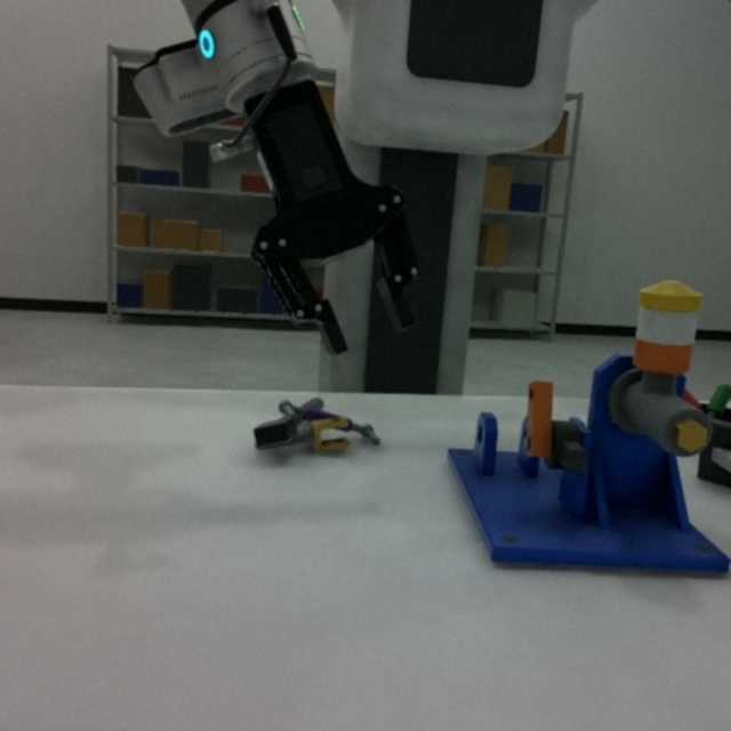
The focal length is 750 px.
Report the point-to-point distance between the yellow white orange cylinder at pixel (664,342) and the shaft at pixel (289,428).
Approx. 22.8 cm
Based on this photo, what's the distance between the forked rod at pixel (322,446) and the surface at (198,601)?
Approx. 20.2 cm
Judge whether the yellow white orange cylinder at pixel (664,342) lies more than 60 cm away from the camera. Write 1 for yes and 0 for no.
0
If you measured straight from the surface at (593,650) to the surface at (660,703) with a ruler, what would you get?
Approx. 3.4 cm
